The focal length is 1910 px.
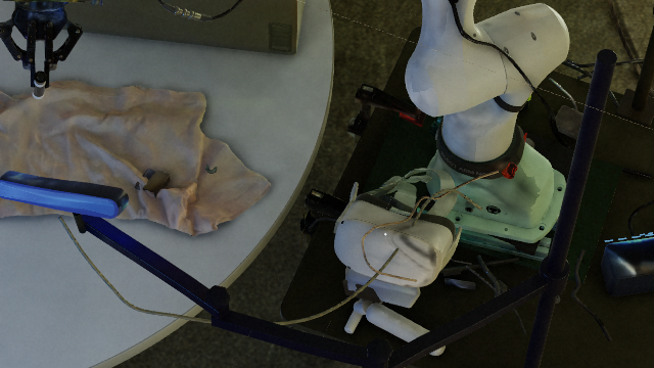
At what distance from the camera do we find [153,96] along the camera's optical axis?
10.549 ft

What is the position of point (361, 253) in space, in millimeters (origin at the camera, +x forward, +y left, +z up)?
(2816, -50, -102)

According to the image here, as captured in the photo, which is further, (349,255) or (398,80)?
(398,80)

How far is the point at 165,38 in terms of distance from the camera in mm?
3275

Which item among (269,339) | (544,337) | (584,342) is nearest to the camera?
(269,339)

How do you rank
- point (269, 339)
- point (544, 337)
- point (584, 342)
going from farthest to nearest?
point (584, 342) > point (544, 337) > point (269, 339)

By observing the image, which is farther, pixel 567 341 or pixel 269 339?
pixel 567 341

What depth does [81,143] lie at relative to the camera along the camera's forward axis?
316.1 centimetres

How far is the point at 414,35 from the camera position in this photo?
3.275 metres

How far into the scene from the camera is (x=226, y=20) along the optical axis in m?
3.221

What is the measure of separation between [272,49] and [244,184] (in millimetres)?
270

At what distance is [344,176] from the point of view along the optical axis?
10.251 ft

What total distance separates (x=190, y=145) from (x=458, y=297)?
1.686ft

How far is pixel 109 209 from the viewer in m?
2.435

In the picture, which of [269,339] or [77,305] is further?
[77,305]

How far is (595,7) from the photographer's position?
4.238 metres

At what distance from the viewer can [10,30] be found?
2.888 m

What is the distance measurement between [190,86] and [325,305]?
483 millimetres

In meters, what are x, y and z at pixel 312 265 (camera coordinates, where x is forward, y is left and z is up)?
(3.037, 0.024, -0.129)

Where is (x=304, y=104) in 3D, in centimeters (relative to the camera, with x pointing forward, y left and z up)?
(321.9, 3.9, 13.3)

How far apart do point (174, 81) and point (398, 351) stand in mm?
900

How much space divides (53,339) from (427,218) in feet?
2.035

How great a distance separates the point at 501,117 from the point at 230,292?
1137 mm
